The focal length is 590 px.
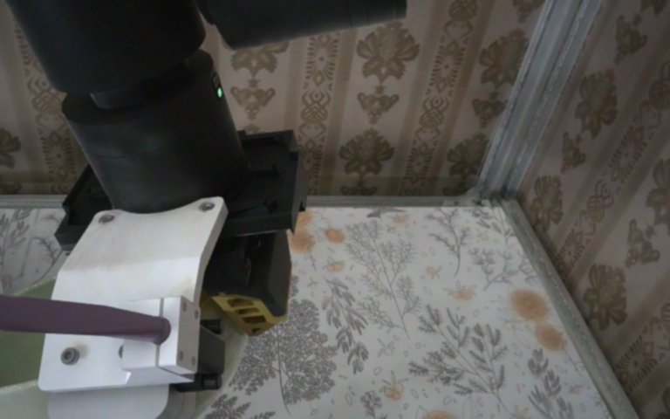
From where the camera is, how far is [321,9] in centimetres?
17.8

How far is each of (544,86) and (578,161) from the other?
0.312ft

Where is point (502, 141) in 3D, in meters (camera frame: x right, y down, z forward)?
(0.203, -0.082, 0.722)

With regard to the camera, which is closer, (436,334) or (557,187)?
(436,334)

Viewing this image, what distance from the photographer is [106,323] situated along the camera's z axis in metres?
0.15

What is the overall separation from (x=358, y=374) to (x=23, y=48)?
447 millimetres

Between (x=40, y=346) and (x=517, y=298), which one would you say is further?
(x=517, y=298)

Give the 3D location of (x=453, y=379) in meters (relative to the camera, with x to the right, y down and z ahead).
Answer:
(0.104, 0.150, 0.524)

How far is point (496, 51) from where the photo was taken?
0.66 metres

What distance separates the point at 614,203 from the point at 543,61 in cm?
16.9

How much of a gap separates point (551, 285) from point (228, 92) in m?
0.42

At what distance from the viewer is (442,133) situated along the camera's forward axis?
2.380ft

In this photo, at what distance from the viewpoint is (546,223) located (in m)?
0.70

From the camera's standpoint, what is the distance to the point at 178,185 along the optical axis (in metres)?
0.22

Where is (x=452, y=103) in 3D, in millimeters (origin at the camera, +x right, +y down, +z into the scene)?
(138, -124, 698)

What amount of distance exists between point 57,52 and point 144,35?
27 millimetres

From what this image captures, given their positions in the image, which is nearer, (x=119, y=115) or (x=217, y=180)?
(x=119, y=115)

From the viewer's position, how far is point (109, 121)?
0.653 ft

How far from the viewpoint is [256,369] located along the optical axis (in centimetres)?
50.5

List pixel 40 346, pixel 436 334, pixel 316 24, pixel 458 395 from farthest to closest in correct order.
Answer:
pixel 436 334 > pixel 458 395 > pixel 40 346 > pixel 316 24

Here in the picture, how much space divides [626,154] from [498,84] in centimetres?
17.7

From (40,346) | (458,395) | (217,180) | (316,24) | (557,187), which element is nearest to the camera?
(316,24)

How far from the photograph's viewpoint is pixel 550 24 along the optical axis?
2.028 feet
